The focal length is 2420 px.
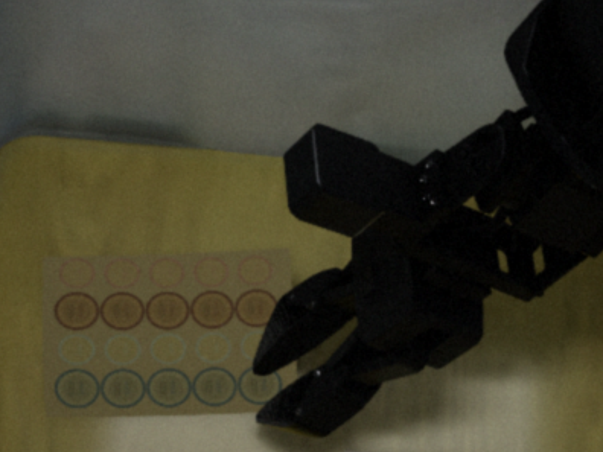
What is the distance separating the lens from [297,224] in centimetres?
157.0

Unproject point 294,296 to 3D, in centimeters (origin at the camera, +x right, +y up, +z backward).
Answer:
(-0.4, -4.2, -145.3)

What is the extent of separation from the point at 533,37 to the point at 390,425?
0.299 meters

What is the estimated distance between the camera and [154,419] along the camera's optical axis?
1485 mm

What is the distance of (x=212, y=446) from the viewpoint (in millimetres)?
1476

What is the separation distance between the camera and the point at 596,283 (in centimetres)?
155.5

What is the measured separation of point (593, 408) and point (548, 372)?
0.037 m

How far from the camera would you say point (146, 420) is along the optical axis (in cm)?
148.4

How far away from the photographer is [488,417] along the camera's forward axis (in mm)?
1496

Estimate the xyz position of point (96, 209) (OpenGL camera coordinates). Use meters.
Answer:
(-0.133, 0.011, -1.570)

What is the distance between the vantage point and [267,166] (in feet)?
5.234

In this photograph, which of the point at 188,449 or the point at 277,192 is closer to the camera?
the point at 188,449

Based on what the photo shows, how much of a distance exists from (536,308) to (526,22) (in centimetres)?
28.3

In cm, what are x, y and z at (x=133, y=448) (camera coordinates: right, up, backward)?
(-10.2, -13.5, -147.3)

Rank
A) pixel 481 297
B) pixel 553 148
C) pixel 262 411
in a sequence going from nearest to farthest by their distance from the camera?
pixel 553 148, pixel 481 297, pixel 262 411

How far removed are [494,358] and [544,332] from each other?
0.126 ft

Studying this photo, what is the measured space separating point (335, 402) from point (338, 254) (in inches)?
7.06

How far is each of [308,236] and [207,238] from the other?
0.065 metres

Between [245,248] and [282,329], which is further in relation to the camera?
[245,248]

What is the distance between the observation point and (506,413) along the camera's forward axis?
1498 millimetres

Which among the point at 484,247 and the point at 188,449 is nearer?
the point at 484,247

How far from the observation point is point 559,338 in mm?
1530

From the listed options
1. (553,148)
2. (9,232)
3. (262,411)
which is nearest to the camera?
(553,148)
